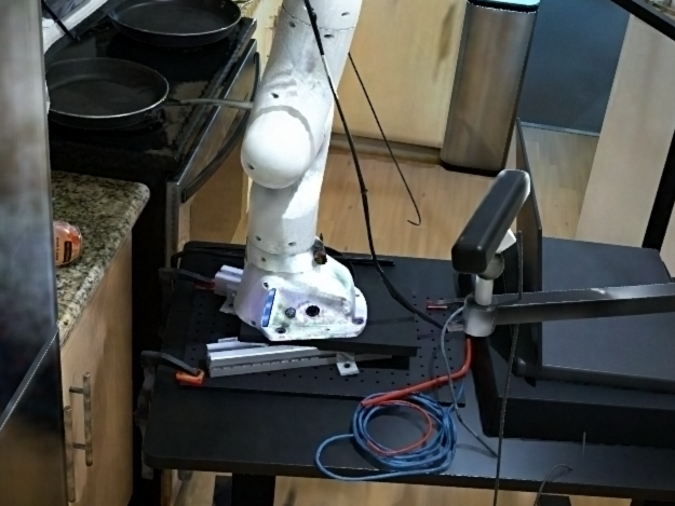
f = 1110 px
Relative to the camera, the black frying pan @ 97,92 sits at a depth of 2.2 m.
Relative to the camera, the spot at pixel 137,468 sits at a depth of 2.5 m.
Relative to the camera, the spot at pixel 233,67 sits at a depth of 2.5 m.
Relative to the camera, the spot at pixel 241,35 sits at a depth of 2.6 m.
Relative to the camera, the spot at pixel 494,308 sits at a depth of 1.1 m.
